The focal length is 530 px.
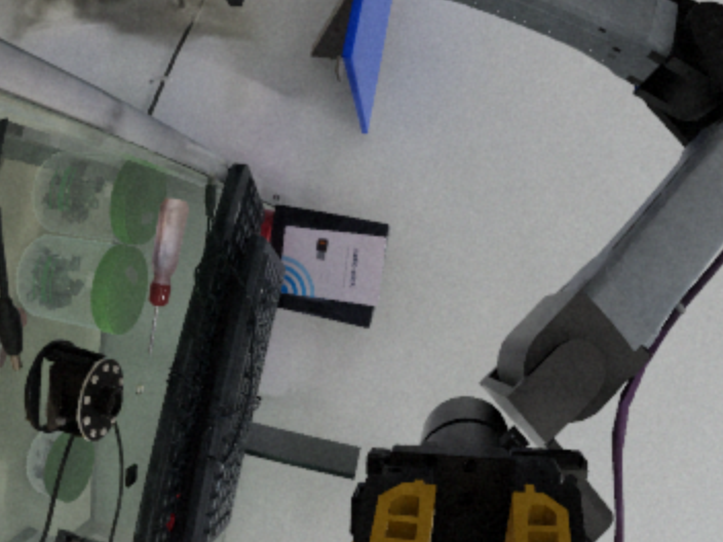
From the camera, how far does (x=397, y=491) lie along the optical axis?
17.8cm

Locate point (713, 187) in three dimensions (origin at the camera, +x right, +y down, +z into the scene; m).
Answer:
(0.224, -0.061, 0.285)

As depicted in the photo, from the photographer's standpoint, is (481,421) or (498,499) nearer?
(498,499)

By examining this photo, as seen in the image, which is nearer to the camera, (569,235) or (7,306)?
(7,306)

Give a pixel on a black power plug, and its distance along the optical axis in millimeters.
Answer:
[13, 333], 214 millimeters

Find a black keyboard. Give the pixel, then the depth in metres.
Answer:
(214, 504), 0.462 metres

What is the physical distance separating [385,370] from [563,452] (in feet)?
1.900

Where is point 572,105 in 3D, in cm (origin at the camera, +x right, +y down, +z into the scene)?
(33.0, -26.7, 76.3)

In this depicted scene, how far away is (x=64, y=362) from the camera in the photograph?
253 mm

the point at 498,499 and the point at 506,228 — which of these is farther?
the point at 506,228

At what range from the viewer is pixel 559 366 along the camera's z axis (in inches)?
10.34

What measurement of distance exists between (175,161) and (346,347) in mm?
449

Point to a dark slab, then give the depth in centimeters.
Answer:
(292, 446), 63.8 centimeters

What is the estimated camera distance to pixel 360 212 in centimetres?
78.2

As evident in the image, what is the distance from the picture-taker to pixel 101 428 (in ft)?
0.869

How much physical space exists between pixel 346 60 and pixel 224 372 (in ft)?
1.060

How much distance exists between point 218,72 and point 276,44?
0.337 feet

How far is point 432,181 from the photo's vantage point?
776 millimetres

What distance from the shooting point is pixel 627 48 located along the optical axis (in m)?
0.311

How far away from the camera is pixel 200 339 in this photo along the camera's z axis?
474mm
